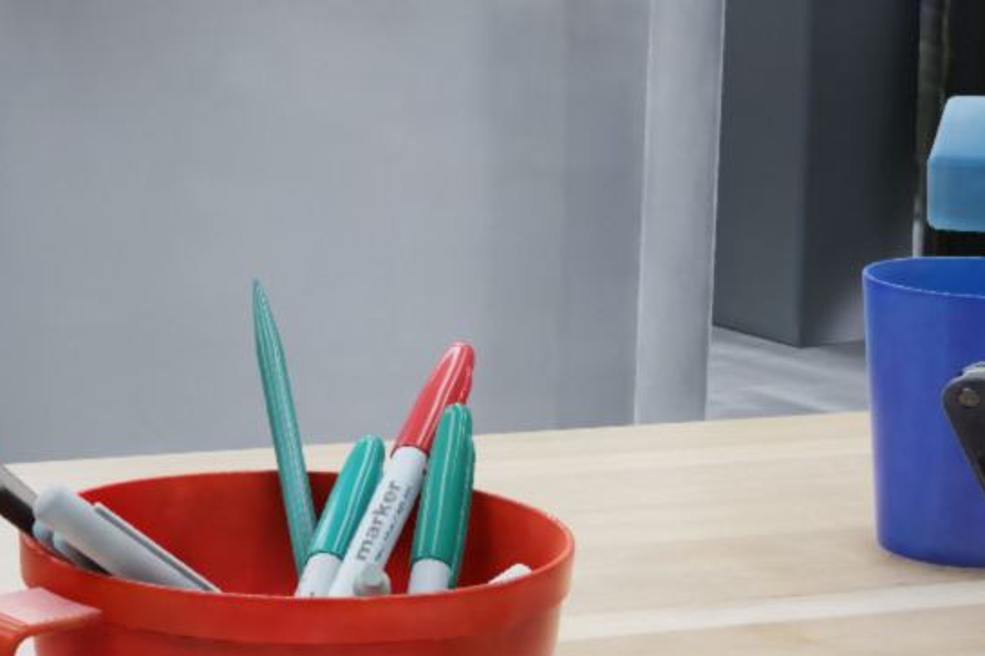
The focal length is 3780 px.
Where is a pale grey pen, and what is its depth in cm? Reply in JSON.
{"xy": [111, 543], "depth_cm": 89.6}
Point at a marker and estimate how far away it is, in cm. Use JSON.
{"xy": [365, 550], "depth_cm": 97.2}
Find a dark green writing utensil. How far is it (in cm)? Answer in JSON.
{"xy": [270, 344], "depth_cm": 104.0}
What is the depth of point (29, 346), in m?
2.44
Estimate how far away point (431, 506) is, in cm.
98.9
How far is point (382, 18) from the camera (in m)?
2.37
